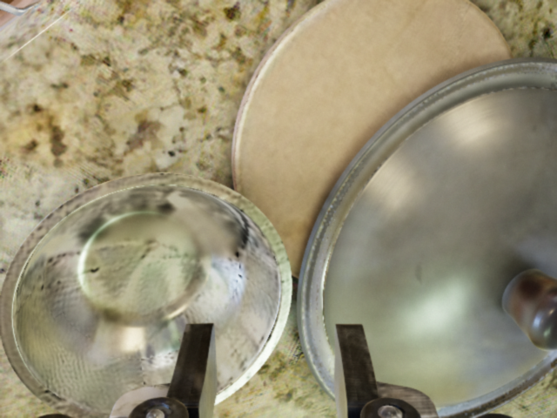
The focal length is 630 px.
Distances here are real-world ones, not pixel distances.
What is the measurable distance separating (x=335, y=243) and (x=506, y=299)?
0.356ft

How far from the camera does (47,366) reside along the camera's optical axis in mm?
302

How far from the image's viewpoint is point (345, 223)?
358mm

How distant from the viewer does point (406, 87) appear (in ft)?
1.121

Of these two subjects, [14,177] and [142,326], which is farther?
[142,326]

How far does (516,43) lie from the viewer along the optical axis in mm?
366

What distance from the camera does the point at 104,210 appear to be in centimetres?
31.5

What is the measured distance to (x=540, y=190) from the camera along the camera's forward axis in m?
0.360

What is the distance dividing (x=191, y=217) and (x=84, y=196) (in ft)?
0.256

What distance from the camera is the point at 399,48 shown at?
331 millimetres

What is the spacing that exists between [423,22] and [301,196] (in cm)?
11.3

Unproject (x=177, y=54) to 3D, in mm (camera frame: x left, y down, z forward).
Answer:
(49, -75, 306)

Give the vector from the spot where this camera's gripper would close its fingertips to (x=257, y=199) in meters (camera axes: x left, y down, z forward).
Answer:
(0.011, -0.045, 0.167)

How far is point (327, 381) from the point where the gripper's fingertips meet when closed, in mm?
242

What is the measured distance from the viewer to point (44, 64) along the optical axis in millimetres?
288

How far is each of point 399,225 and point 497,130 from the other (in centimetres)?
7.7

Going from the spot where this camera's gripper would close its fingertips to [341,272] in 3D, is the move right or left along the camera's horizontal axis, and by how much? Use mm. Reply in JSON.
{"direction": "right", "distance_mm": 38}

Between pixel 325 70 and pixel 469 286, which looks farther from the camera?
pixel 469 286

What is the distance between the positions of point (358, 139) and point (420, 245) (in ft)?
0.228

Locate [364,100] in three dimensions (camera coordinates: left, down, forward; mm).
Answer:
(-46, -58, 336)

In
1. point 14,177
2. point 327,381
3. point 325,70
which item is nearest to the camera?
point 14,177

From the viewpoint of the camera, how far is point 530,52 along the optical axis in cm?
37.2

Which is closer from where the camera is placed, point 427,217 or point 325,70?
point 325,70

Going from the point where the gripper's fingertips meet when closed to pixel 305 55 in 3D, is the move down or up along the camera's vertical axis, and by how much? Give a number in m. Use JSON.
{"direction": "up", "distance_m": 0.117}

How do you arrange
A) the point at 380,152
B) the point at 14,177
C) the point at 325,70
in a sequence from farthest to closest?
the point at 380,152 > the point at 325,70 > the point at 14,177

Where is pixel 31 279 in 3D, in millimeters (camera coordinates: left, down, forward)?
(116, 33, 294)

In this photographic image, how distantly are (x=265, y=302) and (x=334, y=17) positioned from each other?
15.0cm
